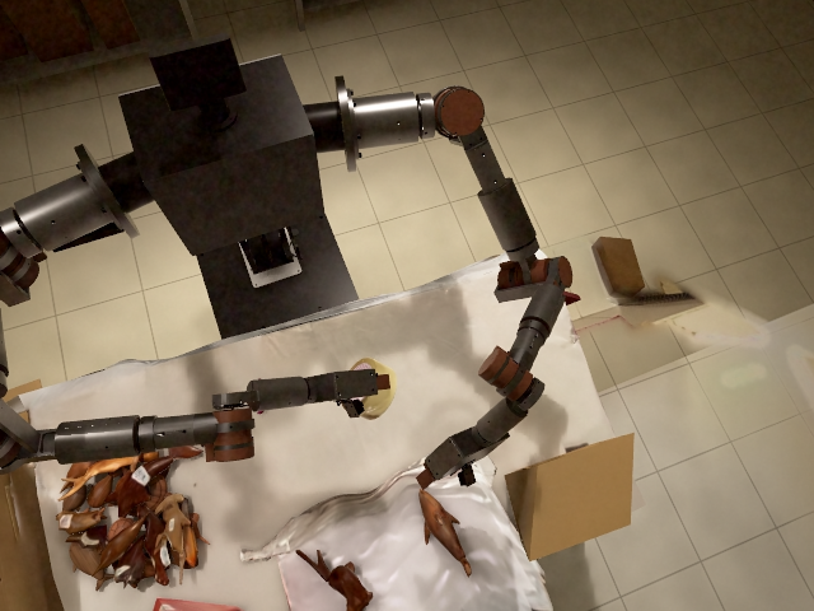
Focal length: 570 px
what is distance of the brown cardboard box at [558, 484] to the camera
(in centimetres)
104.7 cm.
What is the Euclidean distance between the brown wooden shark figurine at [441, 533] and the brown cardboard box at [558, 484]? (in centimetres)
29.8 cm.
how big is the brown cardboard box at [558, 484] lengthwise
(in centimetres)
24.0 cm.
